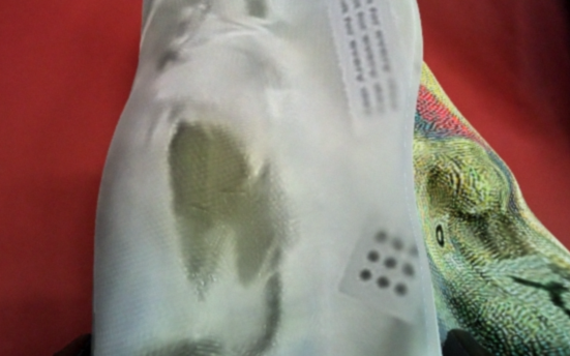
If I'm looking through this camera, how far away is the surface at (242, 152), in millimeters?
Around 76 millimeters.

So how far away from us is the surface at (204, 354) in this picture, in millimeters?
Around 73 millimeters.

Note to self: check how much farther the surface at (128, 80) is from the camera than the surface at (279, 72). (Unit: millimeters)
Around 70 millimeters.

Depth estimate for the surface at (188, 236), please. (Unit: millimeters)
Around 79 millimeters.

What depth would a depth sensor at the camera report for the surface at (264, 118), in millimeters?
Around 83 millimeters.

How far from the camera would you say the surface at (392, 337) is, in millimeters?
Around 72 millimeters.

